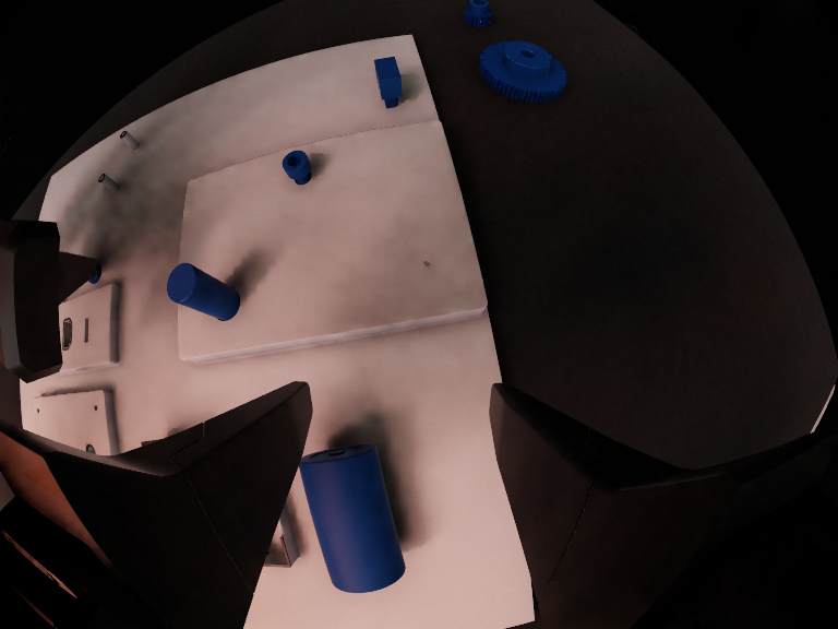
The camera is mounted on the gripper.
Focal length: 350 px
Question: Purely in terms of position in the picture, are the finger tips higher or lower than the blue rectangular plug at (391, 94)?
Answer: In the picture, the finger tips appear lower than the blue rectangular plug at (391, 94).

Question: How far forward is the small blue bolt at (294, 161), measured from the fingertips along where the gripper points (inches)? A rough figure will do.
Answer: The small blue bolt at (294, 161): 3 inches.

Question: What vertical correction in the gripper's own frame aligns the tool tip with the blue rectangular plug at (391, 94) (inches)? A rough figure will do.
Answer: Move 5 inches up.

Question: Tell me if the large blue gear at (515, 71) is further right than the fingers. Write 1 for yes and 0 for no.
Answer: 1

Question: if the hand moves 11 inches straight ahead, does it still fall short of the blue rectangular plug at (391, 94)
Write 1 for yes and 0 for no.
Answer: 0

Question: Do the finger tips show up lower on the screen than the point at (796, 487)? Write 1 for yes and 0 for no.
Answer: 0.

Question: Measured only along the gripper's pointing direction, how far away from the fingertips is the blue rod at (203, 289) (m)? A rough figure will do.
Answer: I'd say 0.03 meters.

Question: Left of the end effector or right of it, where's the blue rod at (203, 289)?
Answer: It's left for the blue rod at (203, 289).

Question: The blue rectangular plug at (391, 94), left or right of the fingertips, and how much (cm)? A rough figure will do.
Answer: 1 centimeter left, roughly.

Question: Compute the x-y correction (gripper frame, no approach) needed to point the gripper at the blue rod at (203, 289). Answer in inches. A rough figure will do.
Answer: The gripper should go 3 inches left and 1 inch up.

